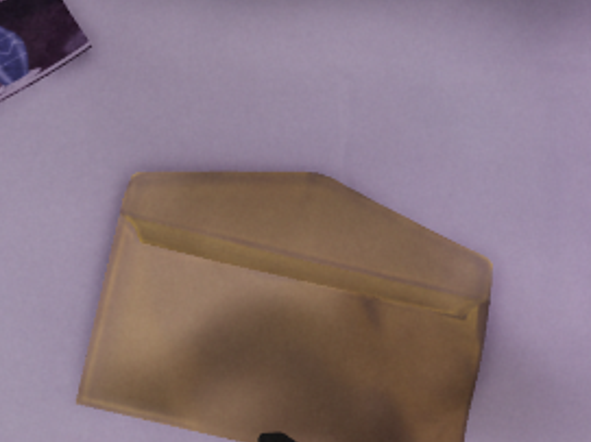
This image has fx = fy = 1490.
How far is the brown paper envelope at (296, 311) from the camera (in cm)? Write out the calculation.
Real size ≈ 21.6 cm
Endpoints: (107, 268), (481, 353)
Size in the image = sqrt((481 - 107)^2 + (353 - 268)^2) = 384 px
Distance from the camera = focal length * real size / size in the image = 1490 * 21.6 / 384 = 83.8 cm
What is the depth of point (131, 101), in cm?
85.9
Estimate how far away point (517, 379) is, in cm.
84.1
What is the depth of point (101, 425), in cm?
81.2
